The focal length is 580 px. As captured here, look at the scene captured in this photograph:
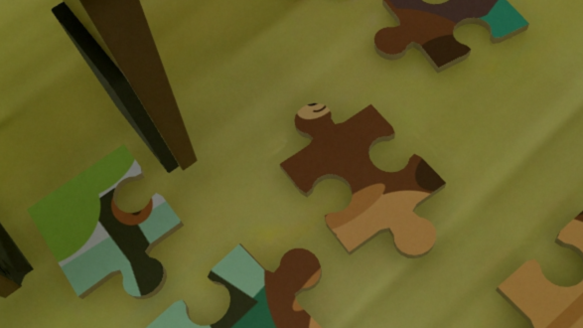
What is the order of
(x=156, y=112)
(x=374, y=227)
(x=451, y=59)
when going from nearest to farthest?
(x=156, y=112) < (x=374, y=227) < (x=451, y=59)

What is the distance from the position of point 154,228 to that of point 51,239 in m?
0.026

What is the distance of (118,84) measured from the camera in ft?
0.346

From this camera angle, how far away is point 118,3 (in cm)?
9.2

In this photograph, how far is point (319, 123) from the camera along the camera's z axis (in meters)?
0.152

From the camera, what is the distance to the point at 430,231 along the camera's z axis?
0.441ft

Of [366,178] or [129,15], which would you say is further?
[366,178]

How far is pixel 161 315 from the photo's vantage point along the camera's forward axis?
13.2 cm

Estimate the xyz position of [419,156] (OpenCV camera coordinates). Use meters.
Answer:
(0.032, -0.002, 0.144)

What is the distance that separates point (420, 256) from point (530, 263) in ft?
0.078

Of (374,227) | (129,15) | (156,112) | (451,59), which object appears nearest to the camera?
(129,15)

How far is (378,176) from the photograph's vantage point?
142 millimetres

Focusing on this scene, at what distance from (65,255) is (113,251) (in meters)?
0.012

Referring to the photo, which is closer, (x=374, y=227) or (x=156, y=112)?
(x=156, y=112)

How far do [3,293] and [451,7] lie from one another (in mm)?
135

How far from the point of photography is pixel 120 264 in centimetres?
13.9

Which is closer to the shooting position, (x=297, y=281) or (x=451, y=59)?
(x=297, y=281)

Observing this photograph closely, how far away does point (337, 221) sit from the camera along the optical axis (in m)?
0.138

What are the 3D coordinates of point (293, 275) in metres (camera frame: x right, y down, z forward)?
(0.000, 0.025, 0.133)

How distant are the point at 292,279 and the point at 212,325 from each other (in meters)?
0.020

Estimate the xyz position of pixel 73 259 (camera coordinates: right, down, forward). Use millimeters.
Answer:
(-52, 23, 141)

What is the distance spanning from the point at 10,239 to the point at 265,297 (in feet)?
0.192

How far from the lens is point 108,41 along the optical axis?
0.096m
